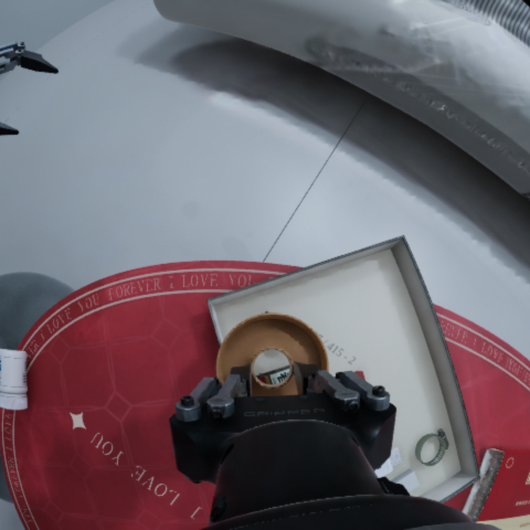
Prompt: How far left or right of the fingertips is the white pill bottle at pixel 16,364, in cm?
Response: 29.2 cm left

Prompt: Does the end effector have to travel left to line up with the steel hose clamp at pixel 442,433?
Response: no

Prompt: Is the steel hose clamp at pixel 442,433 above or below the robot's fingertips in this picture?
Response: below

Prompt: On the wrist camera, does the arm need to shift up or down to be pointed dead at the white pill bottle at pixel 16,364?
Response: down

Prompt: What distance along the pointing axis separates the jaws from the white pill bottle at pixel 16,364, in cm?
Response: around 3.7 cm

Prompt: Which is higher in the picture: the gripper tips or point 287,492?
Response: the gripper tips

